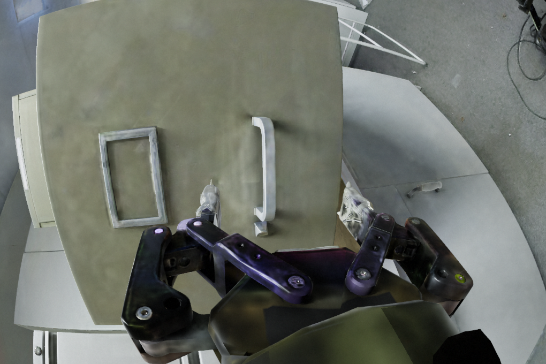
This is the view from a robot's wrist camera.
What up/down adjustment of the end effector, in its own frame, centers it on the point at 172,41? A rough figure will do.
12 cm up

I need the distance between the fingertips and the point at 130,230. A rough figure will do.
14 cm

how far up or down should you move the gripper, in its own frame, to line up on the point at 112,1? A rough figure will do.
16 cm up

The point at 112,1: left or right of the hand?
left

